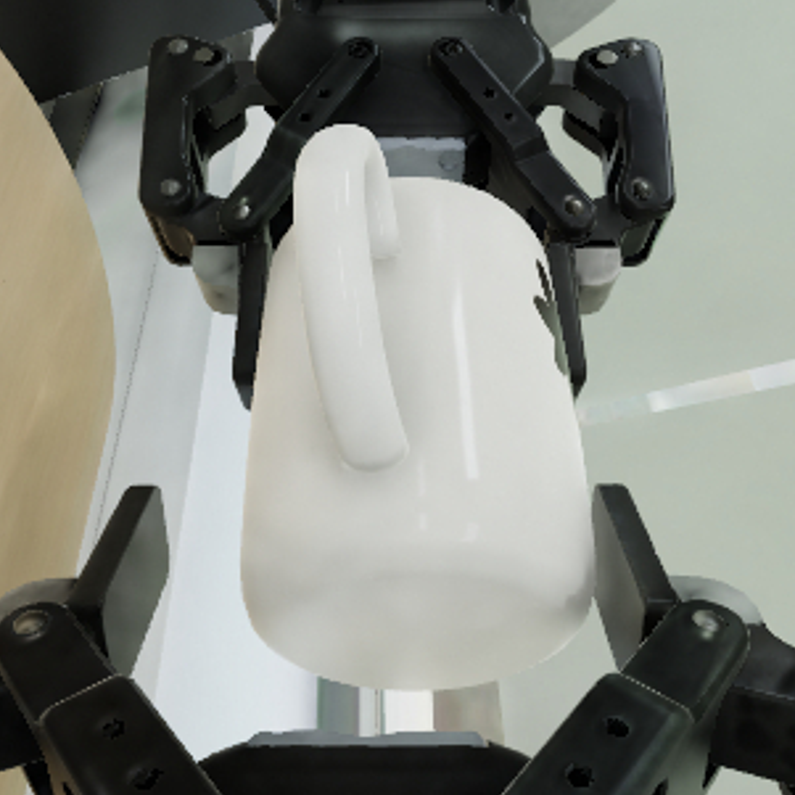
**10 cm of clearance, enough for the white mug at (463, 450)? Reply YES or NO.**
YES

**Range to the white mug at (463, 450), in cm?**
14.0 cm

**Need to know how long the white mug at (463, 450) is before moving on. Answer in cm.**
10.8 cm

